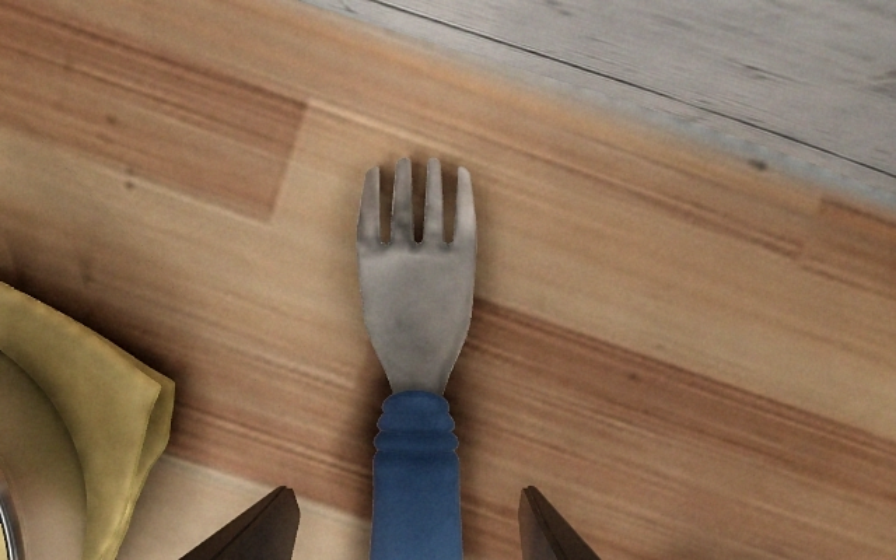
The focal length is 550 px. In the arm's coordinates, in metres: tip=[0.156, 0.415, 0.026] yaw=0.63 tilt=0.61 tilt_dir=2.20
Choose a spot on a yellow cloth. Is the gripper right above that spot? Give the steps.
Yellow cloth: at (121, 415)
Going straight down, the gripper lands at: (410, 486)
Offset right in the image ≈ -0.064 m
Offset up in the image ≈ 0.016 m
Image right, in the arm's axes = (cos(yaw), sin(yaw)) = (cos(0.63), sin(0.63)) = (0.808, 0.589)
Image up, in the arm's axes = (-sin(yaw), cos(yaw)) = (-0.589, 0.808)
Move = offset right × image right + offset up × image up = -0.064 × (0.808, 0.589) + 0.016 × (-0.589, 0.808) = (-0.061, -0.025) m
Target = tip + move = (0.156, 0.415) + (-0.061, -0.025) = (0.095, 0.390) m
Distance to move = √((-0.061)² + (-0.025)²) = 0.066 m
Lined up (within 0.02 m)? 0.066 ≥ 0.02, so no
